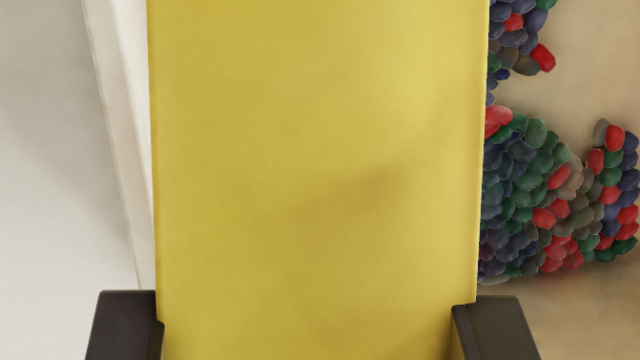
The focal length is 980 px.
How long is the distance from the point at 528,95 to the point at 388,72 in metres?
0.13

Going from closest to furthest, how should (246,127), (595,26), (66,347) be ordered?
(246,127) → (595,26) → (66,347)

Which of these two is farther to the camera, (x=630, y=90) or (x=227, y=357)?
(x=630, y=90)

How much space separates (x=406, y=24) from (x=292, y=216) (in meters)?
0.02

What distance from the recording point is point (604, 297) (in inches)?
8.76

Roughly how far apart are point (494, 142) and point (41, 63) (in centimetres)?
9.5

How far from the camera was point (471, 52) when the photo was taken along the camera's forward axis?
8.8 centimetres

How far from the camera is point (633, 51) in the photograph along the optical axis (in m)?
0.21

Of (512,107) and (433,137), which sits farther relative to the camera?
(512,107)

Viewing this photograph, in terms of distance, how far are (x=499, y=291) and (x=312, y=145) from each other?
0.480ft

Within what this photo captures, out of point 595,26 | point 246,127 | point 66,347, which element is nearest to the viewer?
point 246,127

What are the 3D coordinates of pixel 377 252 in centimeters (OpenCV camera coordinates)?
(0.5, 0.7, 9.0)

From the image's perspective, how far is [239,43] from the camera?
0.09 m

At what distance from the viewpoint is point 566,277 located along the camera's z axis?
229mm

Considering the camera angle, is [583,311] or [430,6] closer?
[430,6]

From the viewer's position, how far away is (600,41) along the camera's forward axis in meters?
0.20

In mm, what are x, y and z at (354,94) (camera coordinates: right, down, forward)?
(3, -8, 87)

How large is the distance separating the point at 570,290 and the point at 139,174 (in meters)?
0.12

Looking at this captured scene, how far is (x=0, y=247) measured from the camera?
219 mm

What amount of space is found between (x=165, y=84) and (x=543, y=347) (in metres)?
0.15

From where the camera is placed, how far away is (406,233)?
91 mm

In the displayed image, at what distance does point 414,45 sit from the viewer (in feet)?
0.29

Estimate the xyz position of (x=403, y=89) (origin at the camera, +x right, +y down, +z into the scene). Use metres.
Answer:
(0.007, -0.008, 0.088)
